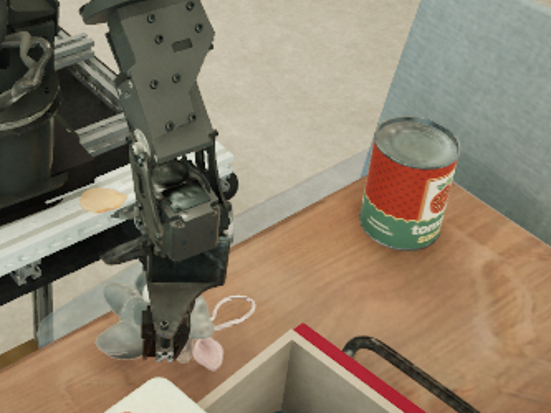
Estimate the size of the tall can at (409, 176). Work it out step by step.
Physical size ~ 10.2 cm
Edges: (395, 249), (422, 117)
Size in pixels = sqrt((422 - 395)**2 + (249 - 117)**2) = 135 px
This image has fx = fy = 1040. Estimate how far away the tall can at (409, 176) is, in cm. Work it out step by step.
Distance = focal length * physical size / size in pixels = 1040 * 10.2 / 135 = 78.6 cm
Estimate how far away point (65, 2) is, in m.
2.381
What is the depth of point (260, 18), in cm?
237.8
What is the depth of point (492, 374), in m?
0.692
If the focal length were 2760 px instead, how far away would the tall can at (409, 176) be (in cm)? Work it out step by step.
Distance = focal length * physical size / size in pixels = 2760 * 10.2 / 135 = 208.5 cm
